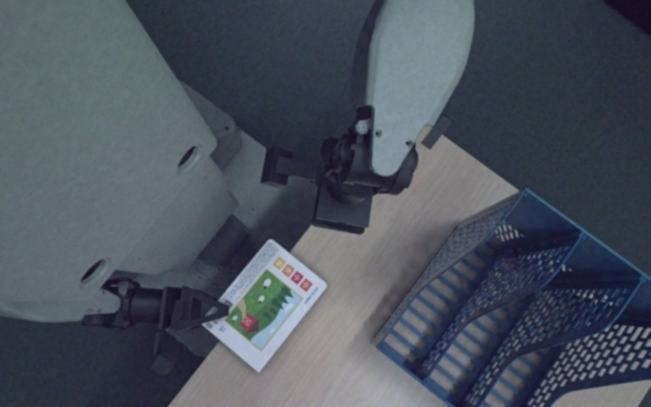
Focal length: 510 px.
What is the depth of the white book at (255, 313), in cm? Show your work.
True span ≈ 17.9 cm
Opposite edges: (228, 348), (299, 261)
Span in the image = √((299 - 228)² + (348 - 261)²) = 112 px
Distance = focal length × true span / span in the image = 510 × 17.9 / 112 = 81.5 cm
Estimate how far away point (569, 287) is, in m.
0.739
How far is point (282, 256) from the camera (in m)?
0.846
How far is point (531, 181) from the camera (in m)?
1.546
